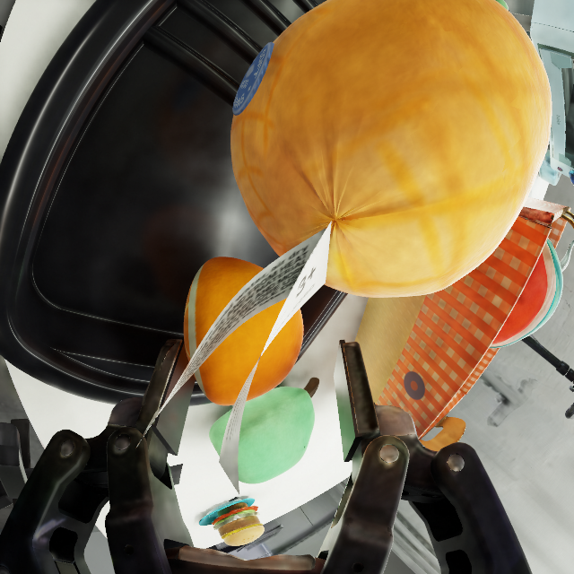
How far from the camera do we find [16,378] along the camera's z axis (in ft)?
0.305

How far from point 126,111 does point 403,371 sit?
0.685 ft

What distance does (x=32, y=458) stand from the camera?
937 millimetres

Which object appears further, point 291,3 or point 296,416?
point 296,416

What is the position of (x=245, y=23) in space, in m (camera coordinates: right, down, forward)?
(-0.015, -0.094, 0.074)

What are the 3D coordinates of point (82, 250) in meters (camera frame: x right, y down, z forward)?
(-0.075, -0.013, 0.088)

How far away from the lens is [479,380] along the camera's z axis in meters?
1.116

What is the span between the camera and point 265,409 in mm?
180

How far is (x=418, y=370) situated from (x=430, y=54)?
0.179 metres

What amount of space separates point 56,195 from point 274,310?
3.32 inches

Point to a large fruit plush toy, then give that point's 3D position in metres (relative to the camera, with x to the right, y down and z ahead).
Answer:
[400,122], at (0.016, -0.023, 0.034)

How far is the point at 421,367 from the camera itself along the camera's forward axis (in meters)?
0.168

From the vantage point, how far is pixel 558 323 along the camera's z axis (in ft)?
2.567

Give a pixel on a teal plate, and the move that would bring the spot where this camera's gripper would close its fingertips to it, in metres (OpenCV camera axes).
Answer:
(210, 517), offset (-0.111, 0.340, 0.239)

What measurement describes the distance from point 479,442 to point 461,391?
1237 millimetres

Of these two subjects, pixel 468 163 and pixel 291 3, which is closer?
pixel 468 163

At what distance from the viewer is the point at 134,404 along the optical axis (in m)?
0.078

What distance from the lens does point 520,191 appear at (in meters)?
0.040

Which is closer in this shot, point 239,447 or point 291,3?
point 291,3

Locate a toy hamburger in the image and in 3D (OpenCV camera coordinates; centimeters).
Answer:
(238, 532), at (-6.9, 34.8, 30.7)
